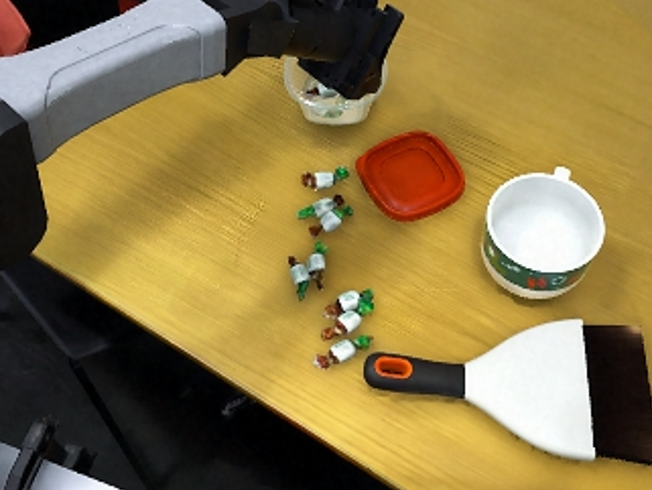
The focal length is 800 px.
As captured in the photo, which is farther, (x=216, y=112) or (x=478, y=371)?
(x=216, y=112)

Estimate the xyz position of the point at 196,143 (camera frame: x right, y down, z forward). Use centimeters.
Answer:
(-16.0, -12.6, 99.0)

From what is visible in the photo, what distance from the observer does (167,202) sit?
3.105 ft

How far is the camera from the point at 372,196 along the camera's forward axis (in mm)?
934

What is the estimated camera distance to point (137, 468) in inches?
55.17

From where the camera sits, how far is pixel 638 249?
89.4cm

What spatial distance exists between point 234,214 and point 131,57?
14.57 inches

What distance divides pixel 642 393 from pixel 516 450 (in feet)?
0.450

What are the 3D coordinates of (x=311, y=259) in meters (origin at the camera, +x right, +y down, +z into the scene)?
(-0.015, 0.016, 0.882)

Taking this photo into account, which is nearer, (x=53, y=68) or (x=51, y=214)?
(x=53, y=68)

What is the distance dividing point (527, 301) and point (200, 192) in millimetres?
399

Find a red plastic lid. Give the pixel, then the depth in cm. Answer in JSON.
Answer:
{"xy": [417, 181], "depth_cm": 94.3}

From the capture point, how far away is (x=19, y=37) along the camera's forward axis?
113.9 centimetres

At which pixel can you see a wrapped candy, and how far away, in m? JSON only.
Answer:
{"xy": [338, 352], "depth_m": 0.825}

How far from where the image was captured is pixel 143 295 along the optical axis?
0.884m

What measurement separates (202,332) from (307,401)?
13.9 centimetres

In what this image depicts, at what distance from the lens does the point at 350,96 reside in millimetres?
810

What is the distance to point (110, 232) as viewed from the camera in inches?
36.51

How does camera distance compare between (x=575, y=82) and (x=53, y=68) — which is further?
(x=575, y=82)
